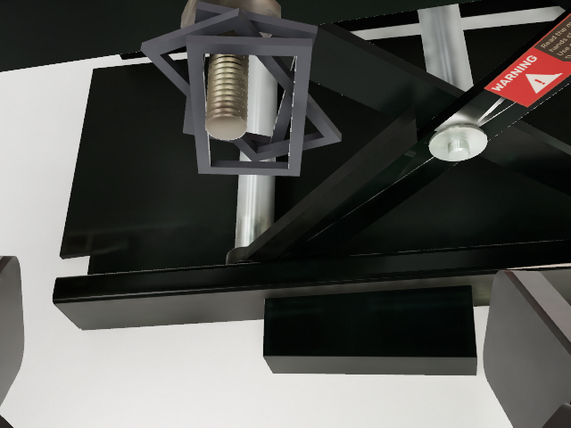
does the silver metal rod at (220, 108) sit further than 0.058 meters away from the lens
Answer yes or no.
Yes.
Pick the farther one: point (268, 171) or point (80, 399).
Point (80, 399).
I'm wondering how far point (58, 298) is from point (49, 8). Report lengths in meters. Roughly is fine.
0.23 meters.
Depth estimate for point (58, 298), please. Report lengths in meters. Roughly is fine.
0.46 meters.
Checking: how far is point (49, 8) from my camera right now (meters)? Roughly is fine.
0.27 meters.
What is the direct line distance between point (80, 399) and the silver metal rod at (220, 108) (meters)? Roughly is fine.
0.38 meters.
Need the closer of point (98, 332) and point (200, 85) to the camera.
Point (200, 85).
